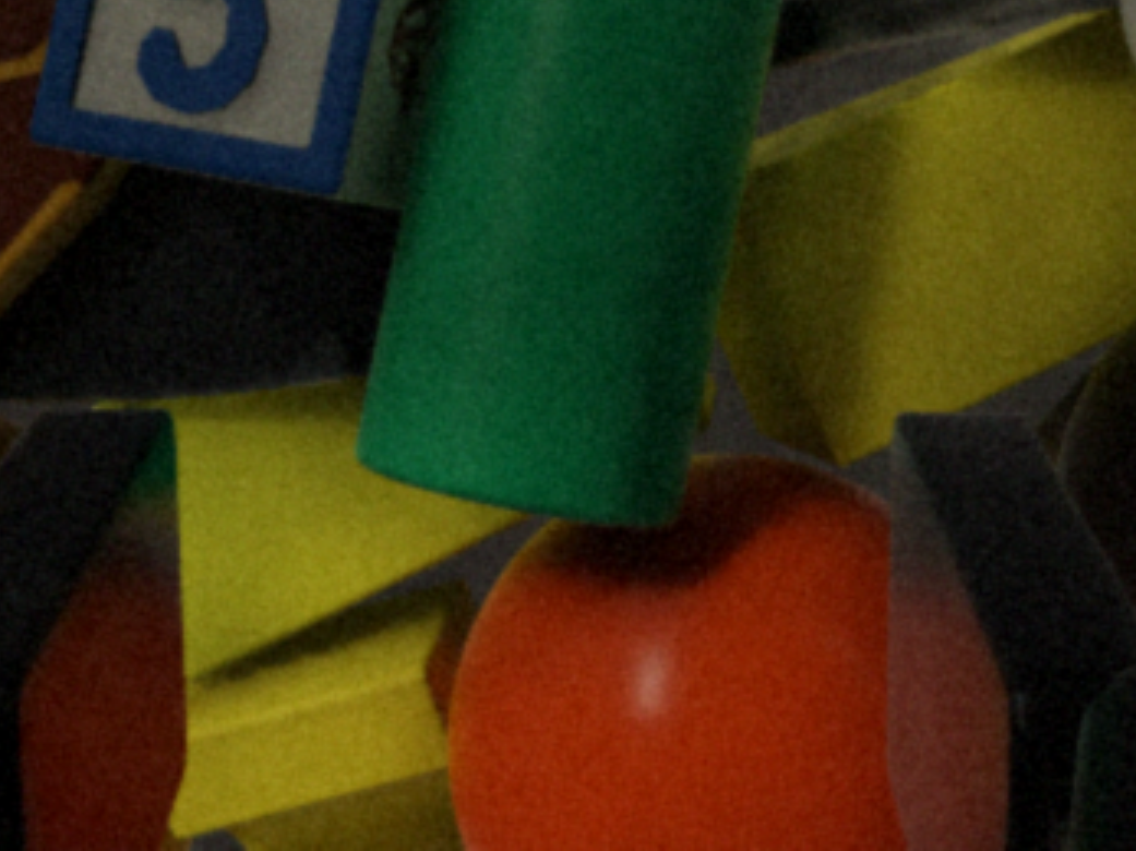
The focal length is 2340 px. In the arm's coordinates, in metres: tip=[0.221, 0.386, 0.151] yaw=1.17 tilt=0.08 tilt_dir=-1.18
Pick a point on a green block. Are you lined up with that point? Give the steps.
Green block: at (545, 175)
Where the gripper would land: (591, 266)
Gap right in the image ≈ -0.004 m
Gap up in the image ≈ 0.007 m
Image right, in the arm's axes = (cos(yaw), sin(yaw)) = (cos(1.17), sin(1.17)) = (0.390, 0.921)
Image up, in the arm's axes = (-sin(yaw), cos(yaw)) = (-0.921, 0.390)
Move = gap right × image right + gap up × image up = -0.004 × (0.390, 0.921) + 0.007 × (-0.921, 0.390) = (-0.008, -0.001) m
Target = tip + move = (0.221, 0.386) + (-0.008, -0.001) = (0.213, 0.385) m
Distance to move = √((-0.008)² + (-0.001)²) = 0.008 m
Lined up (within 0.02 m)? 0.008 < 0.02, so yes
